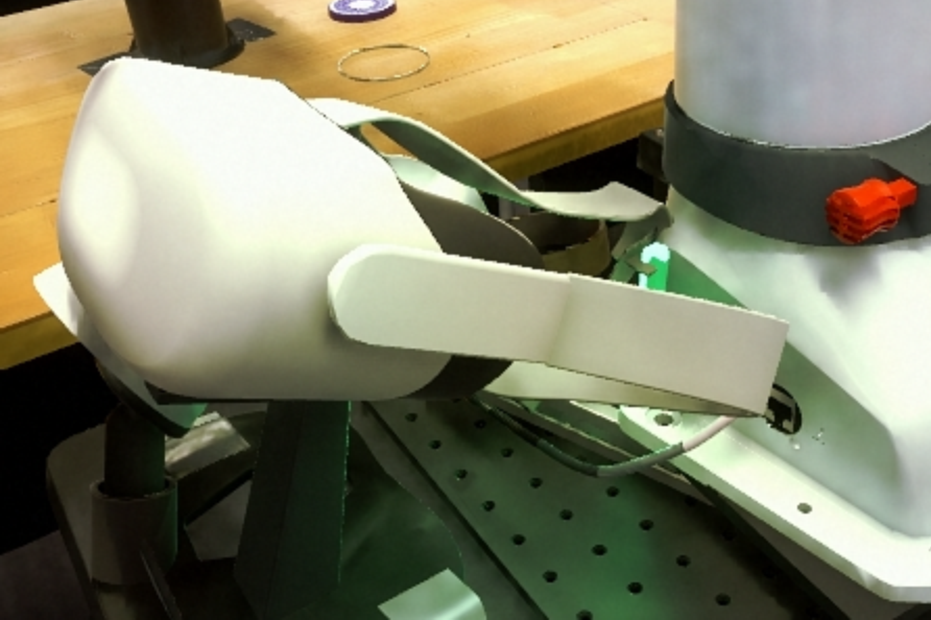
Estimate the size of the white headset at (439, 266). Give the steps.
Actual size ~ 23.8 cm
Endpoints: (58, 212), (757, 311)
Size in pixels = sqrt((757 - 58)**2 + (311 - 212)**2) = 706 px
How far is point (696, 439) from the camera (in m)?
0.437
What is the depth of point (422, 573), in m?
0.466
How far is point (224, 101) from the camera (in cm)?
36.3
